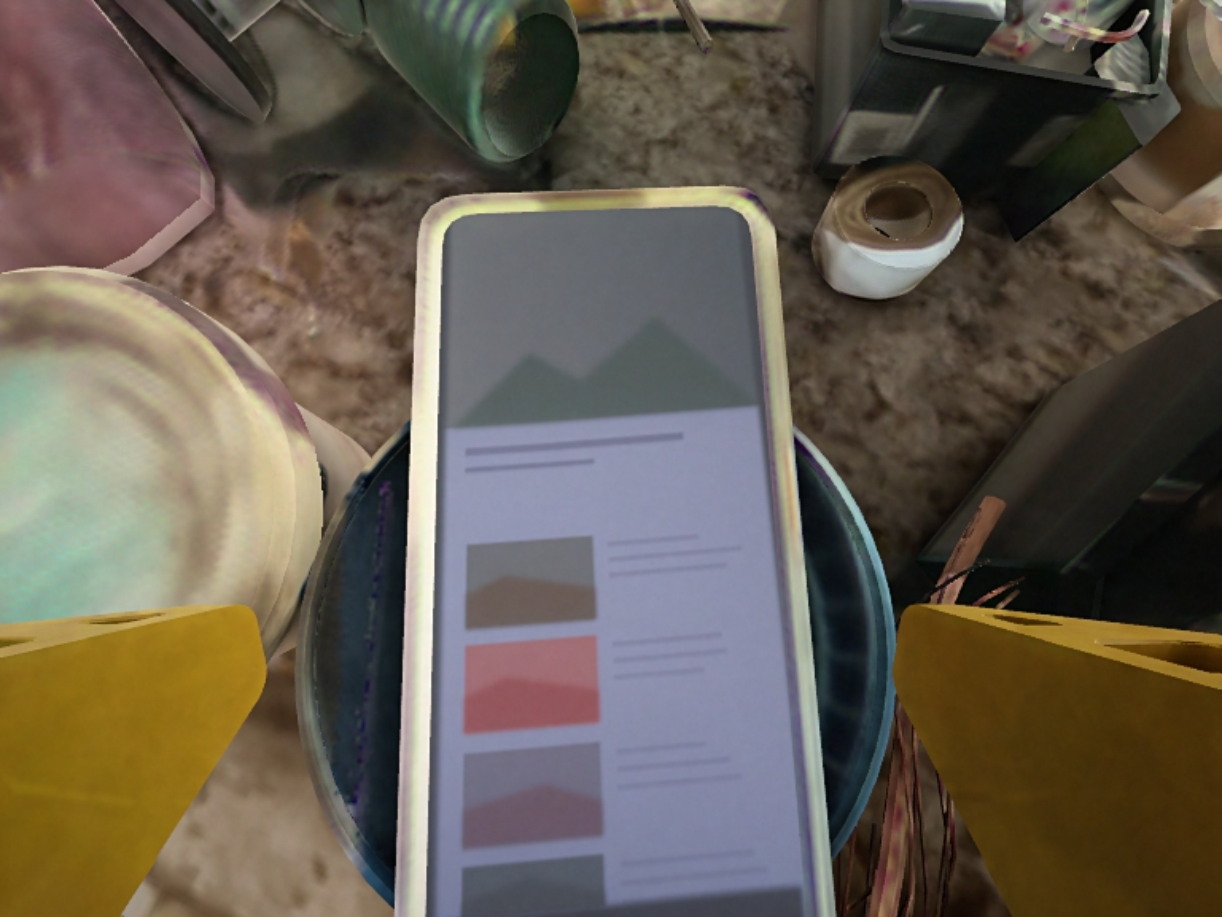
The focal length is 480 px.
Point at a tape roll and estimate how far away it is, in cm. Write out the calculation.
Location: (874, 274)
Edge pixels: (838, 182), (929, 272)
Apparent size = √((929 − 838)² + (272 − 182)²) = 128 px
Physical size ≈ 5.2 cm
Distance = focal length × physical size / apparent size = 480 × 5.2 / 128 = 19.5 cm
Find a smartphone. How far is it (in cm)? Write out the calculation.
Location: (581, 491)
Edge pixels: (407, 551), (803, 551)
Apparent size = 803 − 407 = 396 px
Physical size ≈ 7.9 cm
Distance = focal length × physical size / apparent size = 480 × 7.9 / 396 = 9.6 cm
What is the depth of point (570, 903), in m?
0.085
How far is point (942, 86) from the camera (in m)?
0.180
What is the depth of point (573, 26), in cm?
19.5
